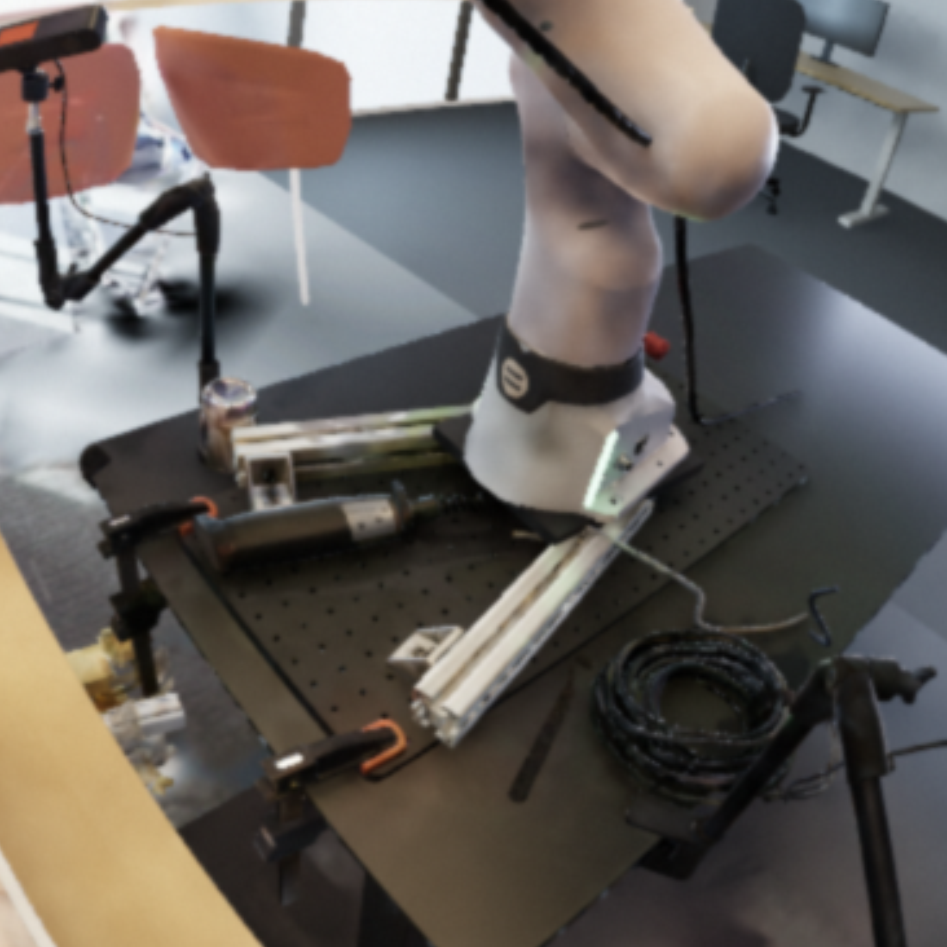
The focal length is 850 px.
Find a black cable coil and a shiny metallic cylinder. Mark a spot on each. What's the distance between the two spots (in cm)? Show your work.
Black cable coil: pixel (759, 710), depth: about 61.3 cm
Shiny metallic cylinder: pixel (226, 402), depth: about 73.2 cm
Offset in the image plane: about 51.0 cm
Depth offset = 73.2 - 61.3 = 11.9 cm
Total distance = sqrt(offset in the image plane^2 + depth offset^2) = sqrt(51.0^2 + 11.9^2) = 52.4 cm
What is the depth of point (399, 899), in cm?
47.1
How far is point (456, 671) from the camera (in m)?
0.570
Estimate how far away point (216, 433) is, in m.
0.736
